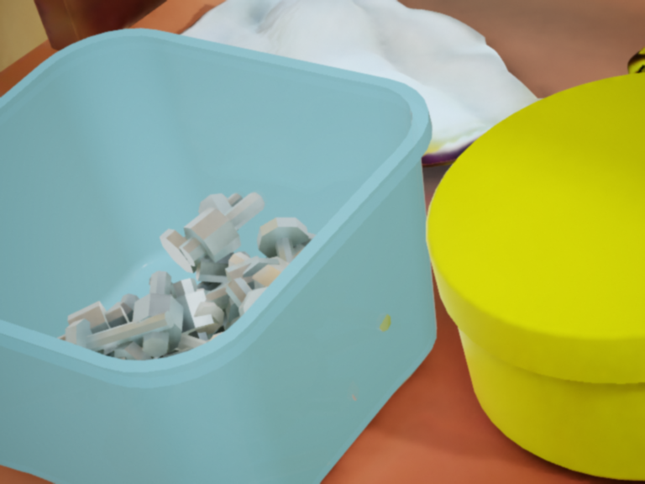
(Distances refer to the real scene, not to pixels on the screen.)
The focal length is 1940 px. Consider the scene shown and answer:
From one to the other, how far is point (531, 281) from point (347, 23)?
16.9cm

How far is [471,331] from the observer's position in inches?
15.50

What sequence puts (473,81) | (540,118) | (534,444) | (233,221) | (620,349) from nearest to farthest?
(620,349) < (534,444) < (540,118) < (233,221) < (473,81)

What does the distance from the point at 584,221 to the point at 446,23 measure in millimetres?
156

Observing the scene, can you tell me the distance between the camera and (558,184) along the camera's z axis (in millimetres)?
409

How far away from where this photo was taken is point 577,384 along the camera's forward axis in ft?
1.256

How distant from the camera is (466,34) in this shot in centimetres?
53.8

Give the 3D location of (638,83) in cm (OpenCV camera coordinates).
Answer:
(7.0, -3.5, 43.2)

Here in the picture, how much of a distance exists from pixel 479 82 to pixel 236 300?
11.2 cm

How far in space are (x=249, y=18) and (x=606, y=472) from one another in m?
0.225

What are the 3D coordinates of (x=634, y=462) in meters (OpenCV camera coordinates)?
(0.063, 0.044, 0.391)

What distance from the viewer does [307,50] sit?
1.758 ft

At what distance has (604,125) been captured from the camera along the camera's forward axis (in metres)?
0.422

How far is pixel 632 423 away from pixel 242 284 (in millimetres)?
97

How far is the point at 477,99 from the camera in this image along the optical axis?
509 millimetres

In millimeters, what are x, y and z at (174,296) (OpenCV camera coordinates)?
(-34, 12, 446)

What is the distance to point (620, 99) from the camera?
0.429m

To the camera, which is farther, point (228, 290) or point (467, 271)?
point (228, 290)

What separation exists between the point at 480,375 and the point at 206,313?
0.225 ft

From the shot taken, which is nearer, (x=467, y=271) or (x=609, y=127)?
(x=467, y=271)

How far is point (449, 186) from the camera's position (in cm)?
41.8

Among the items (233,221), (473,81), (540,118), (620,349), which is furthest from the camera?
(473,81)

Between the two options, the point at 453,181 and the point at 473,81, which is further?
the point at 473,81
